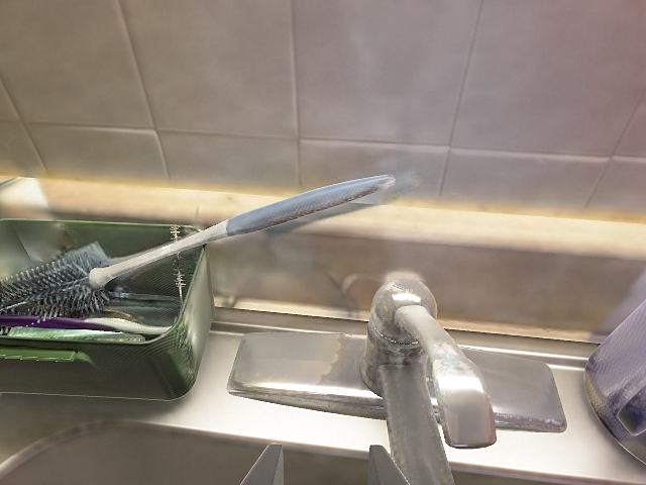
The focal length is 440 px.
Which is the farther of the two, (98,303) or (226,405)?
(98,303)

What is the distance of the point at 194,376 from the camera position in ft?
1.034

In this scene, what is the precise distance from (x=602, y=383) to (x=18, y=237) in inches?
17.55

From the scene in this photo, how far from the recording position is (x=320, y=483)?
0.328 m

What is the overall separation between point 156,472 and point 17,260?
0.206 m

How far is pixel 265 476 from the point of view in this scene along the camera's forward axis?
8.4cm

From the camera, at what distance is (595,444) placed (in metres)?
0.303

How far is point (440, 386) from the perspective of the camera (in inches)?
7.17

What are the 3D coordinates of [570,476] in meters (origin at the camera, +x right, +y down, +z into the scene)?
(0.162, 0.152, 0.288)

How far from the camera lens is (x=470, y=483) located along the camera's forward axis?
0.300m

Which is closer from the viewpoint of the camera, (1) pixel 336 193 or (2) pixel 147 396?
(1) pixel 336 193

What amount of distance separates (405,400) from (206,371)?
16.7 centimetres

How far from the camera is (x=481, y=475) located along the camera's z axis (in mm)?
293

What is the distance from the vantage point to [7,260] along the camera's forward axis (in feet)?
1.169

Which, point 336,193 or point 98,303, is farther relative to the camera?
point 98,303

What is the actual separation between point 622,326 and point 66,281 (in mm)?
405

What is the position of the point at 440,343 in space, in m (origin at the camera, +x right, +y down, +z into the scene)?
(0.055, 0.047, 0.206)
